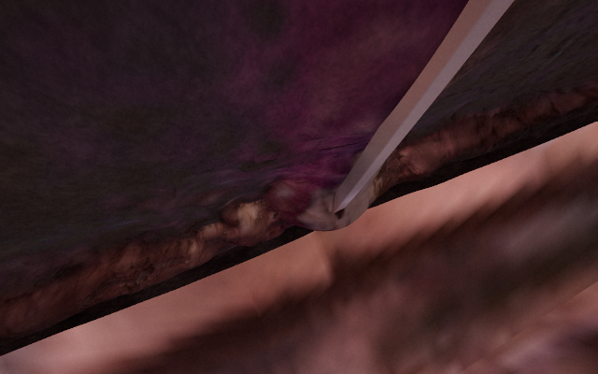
Input: What's the as-the-crow-flies distance from the spot at pixel 462,49 to the long narrow slab at 373,157? (in cm)
Output: 27.9 centimetres.
Input: Verify: the spot at pixel 445,44 has smaller depth from the camera than the long narrow slab at 373,157.
Output: Yep.
Input: What's the straight distance from the spot at pixel 445,50 over to the spot at pixel 445,44? (in cm)
Output: 0.6 centimetres.
Input: Determine whether the spot at pixel 476,37 is positioned farther from the camera than the spot at pixel 381,133.
Output: Nope.
Input: i need the depth for the spot at pixel 474,36
(in cm)
Output: 36.2 centimetres.
